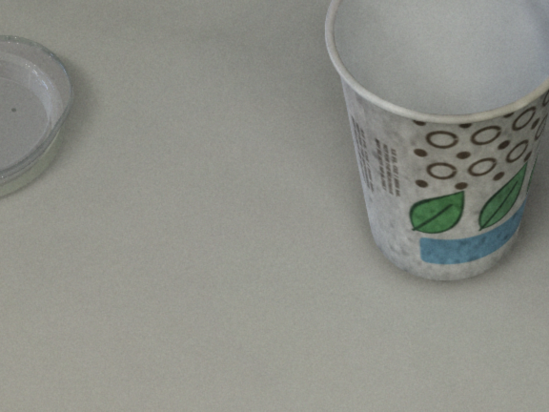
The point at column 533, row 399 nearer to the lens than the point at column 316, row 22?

Yes

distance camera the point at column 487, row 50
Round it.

~81 centimeters

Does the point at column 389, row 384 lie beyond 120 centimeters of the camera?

No

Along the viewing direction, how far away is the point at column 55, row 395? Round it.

~80 centimeters

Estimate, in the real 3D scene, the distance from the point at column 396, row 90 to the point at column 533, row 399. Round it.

~13 centimeters

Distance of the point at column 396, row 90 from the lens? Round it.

~82 centimeters

